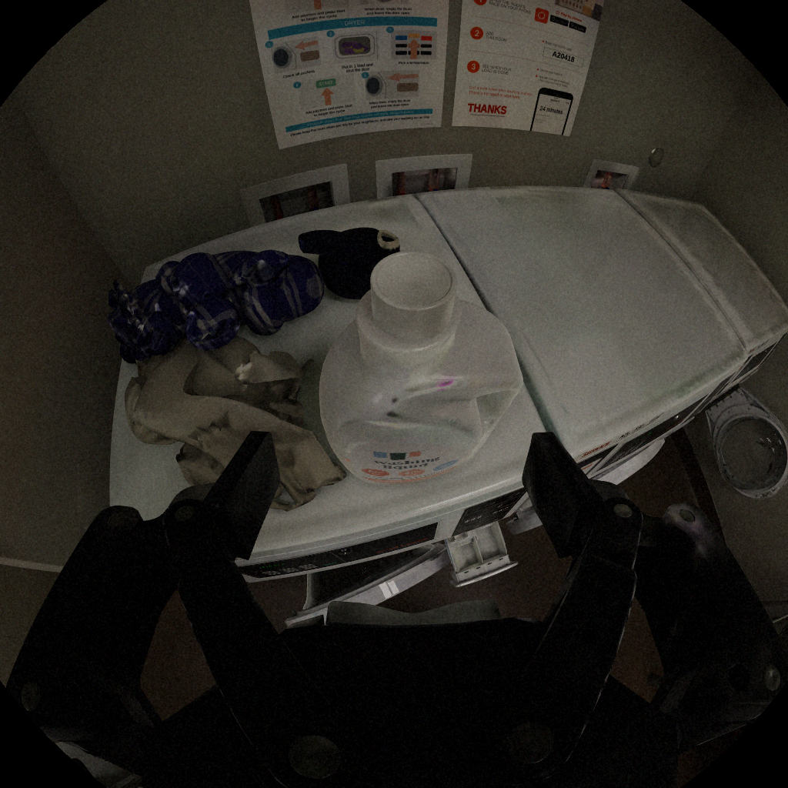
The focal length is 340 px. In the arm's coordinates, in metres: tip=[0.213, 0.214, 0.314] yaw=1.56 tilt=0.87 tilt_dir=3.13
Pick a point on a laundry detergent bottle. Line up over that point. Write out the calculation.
Laundry detergent bottle: pixel (409, 392)
Going straight down, the gripper lands at: (397, 515)
Gap right in the picture ~ 0.006 m
Gap up in the picture ~ 0.052 m
Picture right, in the arm's axes = (cos(yaw), sin(yaw)) = (cos(1.56), sin(1.56)) = (0.011, 1.000)
Picture up, in the arm's axes = (-sin(yaw), cos(yaw)) = (-1.000, 0.011)
Move = gap right * picture right + gap up * picture up = 0.006 * (0.011, 1.000) + 0.052 * (-1.000, 0.011) = (-0.052, 0.007) m
New position = tip + move = (0.213, 0.214) + (-0.052, 0.007) = (0.161, 0.221) m
Distance to move = sqrt((-0.052)**2 + 0.007**2) = 0.052 m
Lined up to begin with (within 0.02 m)? 0.052 >= 0.02, so no
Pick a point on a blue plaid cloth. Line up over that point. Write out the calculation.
Blue plaid cloth: pixel (214, 306)
Going straight down, the gripper lands at: (397, 515)
Gap right in the picture ~ -0.236 m
Gap up in the picture ~ 0.230 m
Picture right, in the arm's axes = (cos(yaw), sin(yaw)) = (cos(1.56), sin(1.56)) = (0.011, 1.000)
Picture up, in the arm's axes = (-sin(yaw), cos(yaw)) = (-1.000, 0.011)
Move = gap right * picture right + gap up * picture up = -0.236 * (0.011, 1.000) + 0.230 * (-1.000, 0.011) = (-0.233, -0.233) m
New position = tip + move = (0.213, 0.214) + (-0.233, -0.233) = (-0.020, -0.019) m
Distance to move = sqrt((-0.233)**2 + (-0.233)**2) = 0.330 m
Lined up to begin with (within 0.02 m)? 0.330 >= 0.02, so no
